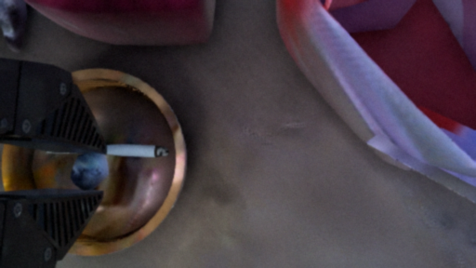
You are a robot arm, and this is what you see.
end effector lateral offset to the white cigarette: Right: 1.1 inches.
camera-to-white cigarette distance: 9.0 inches.
